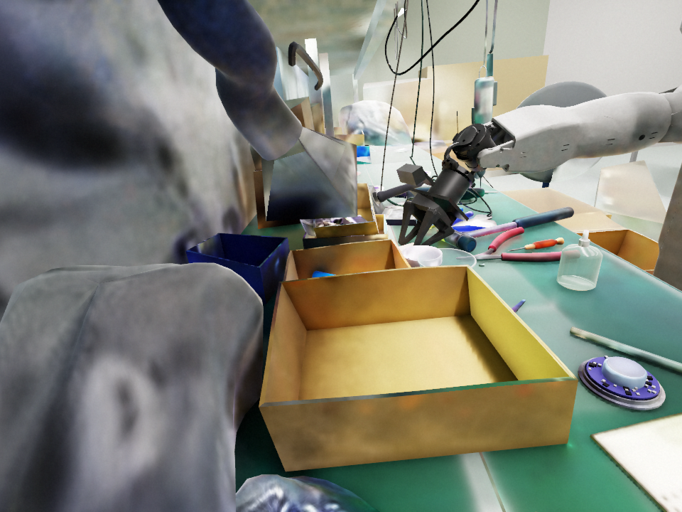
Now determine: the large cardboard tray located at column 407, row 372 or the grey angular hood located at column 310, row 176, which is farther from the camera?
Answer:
the grey angular hood
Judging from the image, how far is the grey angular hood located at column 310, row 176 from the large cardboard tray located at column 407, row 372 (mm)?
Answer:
roughly 297 mm
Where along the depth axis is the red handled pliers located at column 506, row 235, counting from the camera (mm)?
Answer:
roughly 647 mm
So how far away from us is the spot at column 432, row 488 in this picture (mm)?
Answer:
roughly 255 mm
